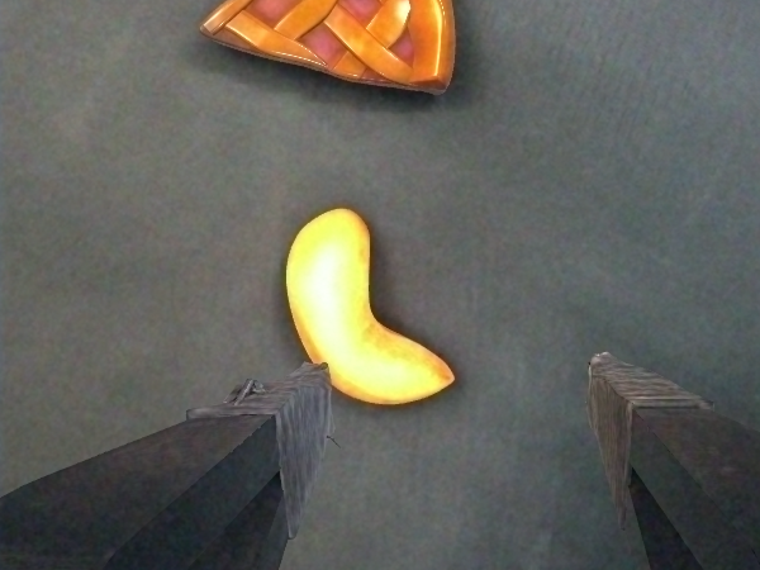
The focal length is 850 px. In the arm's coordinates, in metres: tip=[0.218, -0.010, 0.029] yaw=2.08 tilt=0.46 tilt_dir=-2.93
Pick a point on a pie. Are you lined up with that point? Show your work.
Pie: pixel (322, 8)
Spot straight below the gripper: (420, 307)
Gap right in the picture ≈ -0.029 m
Gap up in the picture ≈ 0.087 m
Picture right, in the arm's axes = (cos(yaw), sin(yaw)) = (cos(2.08), sin(2.08)) = (-0.487, 0.873)
Picture up, in the arm's axes = (-sin(yaw), cos(yaw)) = (-0.873, -0.487)
Move = gap right · picture right + gap up · picture up = -0.029 · (-0.487, 0.873) + 0.087 · (-0.873, -0.487) = (-0.062, -0.068) m
Target = tip + move = (0.218, -0.010) + (-0.062, -0.068) = (0.156, -0.078) m
Length of the move = √((-0.062)² + (-0.068)²) = 0.092 m
Lined up (within 0.02 m)? 0.092 ≥ 0.02, so no
